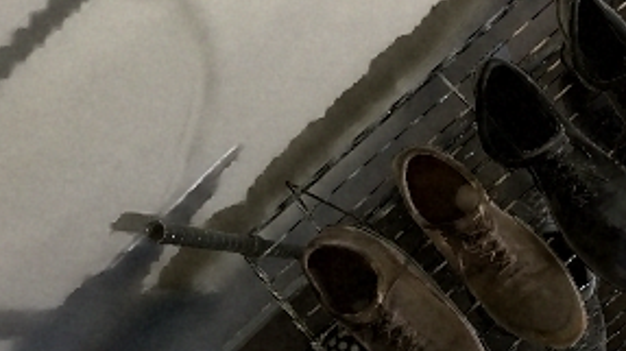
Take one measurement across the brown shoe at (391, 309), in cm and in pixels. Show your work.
Real size ≈ 11.4 cm
Endpoints: (357, 339), (430, 277)
Size in the image = √((430 − 357)² + (339 − 277)²) = 96 px
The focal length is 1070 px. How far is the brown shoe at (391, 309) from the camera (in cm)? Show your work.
Distance from the camera = focal length × real size / size in the image = 1070 × 11.4 / 96 = 127.1 cm
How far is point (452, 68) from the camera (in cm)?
152.4
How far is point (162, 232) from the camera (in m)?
1.102
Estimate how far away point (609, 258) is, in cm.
115.5
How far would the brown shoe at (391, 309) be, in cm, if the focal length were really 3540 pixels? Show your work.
Distance from the camera = focal length × real size / size in the image = 3540 × 11.4 / 96 = 420.4 cm
